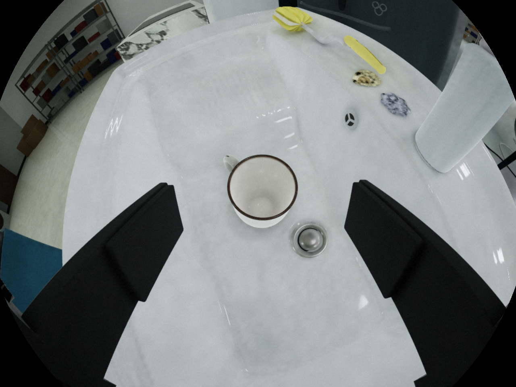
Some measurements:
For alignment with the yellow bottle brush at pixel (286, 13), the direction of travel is right.
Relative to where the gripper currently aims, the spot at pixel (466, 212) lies 20 centimeters right and 2 centimeters down.
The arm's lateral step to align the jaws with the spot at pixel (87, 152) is 23 centimeters left.
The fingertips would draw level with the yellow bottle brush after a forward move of 28 centimeters.
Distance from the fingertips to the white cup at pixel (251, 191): 21 centimeters.
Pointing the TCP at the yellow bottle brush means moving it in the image up.
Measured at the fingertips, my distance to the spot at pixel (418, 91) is 25 centimeters.
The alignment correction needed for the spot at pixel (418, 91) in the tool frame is 20 centimeters right and 9 centimeters up.
